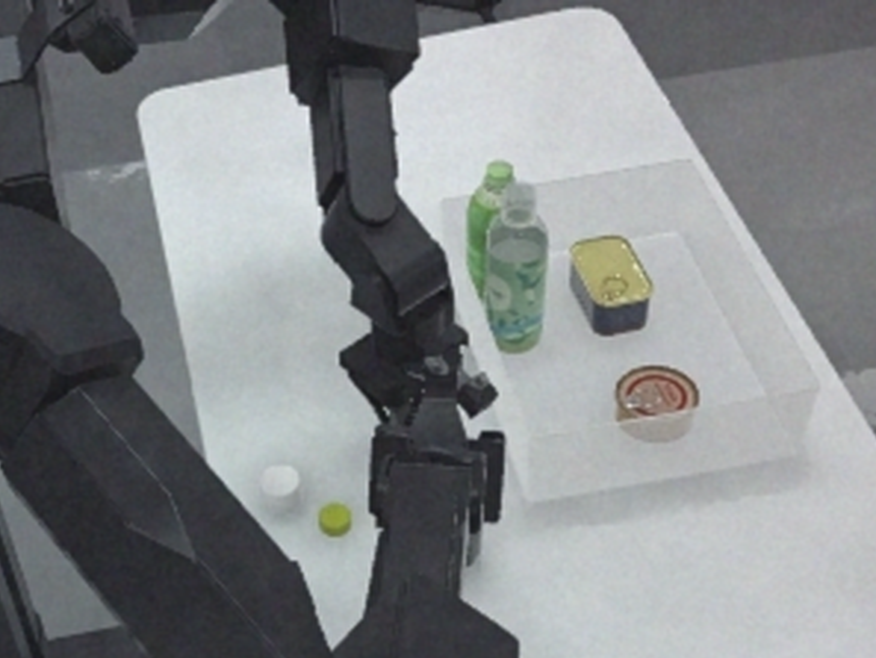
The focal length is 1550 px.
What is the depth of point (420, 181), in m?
1.711
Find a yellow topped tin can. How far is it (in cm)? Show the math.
Pixel: (612, 264)
Edge pixels: (578, 301), (644, 268)
Apparent span = sqrt((644 - 578)**2 + (301 - 268)**2) = 74 px
Real span ~ 7.1 cm
Distance = focal length * real span / apparent span = 1550 * 7.1 / 74 = 148.7 cm
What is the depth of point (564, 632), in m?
1.286
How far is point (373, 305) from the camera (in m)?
1.291
